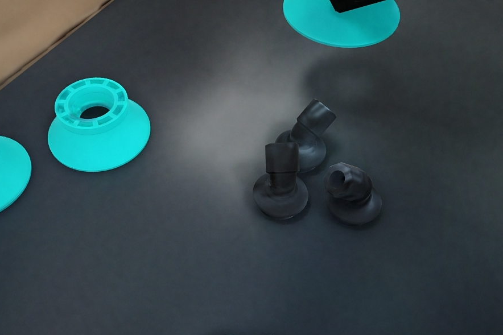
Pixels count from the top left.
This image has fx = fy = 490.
To grasp the dark grey bent fitting at <275, 190>, the gripper must open about 2.5 cm.
The real-world width of the dark grey angled fitting at <362, 206> is close to 2.6 cm.
Based on the photo, the length of the dark grey bent fitting at <275, 190> is estimated at 4.1 cm.
